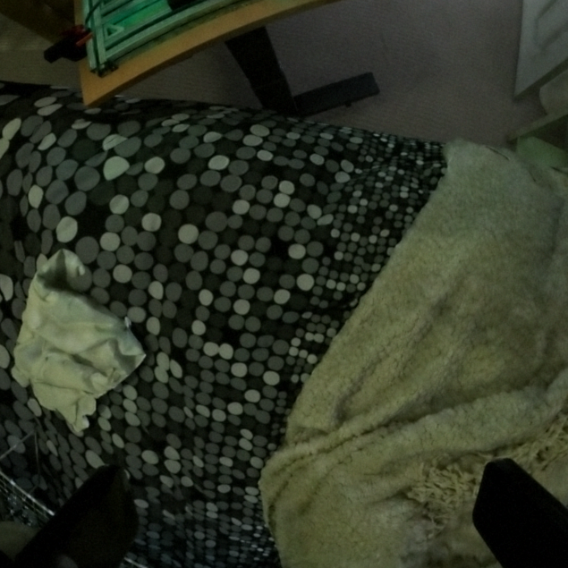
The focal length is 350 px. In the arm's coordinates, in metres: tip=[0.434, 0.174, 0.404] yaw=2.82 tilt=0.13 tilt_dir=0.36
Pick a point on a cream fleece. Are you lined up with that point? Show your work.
Cream fleece: pixel (445, 340)
Spot straight below the gripper: (324, 275)
Error right in the image ≈ 0.157 m
Error up in the image ≈ -0.078 m
Image right, in the arm's axes = (cos(yaw), sin(yaw)) = (cos(2.82), sin(2.82)) = (-0.949, 0.316)
Image up, in the arm's axes = (-sin(yaw), cos(yaw)) = (-0.316, -0.949)
Move = error right · image right + error up · image up = 0.157 · (-0.949, 0.316) + (-0.078) · (-0.316, -0.949) = (-0.124, 0.124) m
New position = tip + move = (0.434, 0.174) + (-0.124, 0.124) = (0.310, 0.298) m
Distance to move = √((-0.124)² + 0.124²) = 0.175 m
Lined up (within 0.02 m)? 0.175 ≥ 0.02, so no
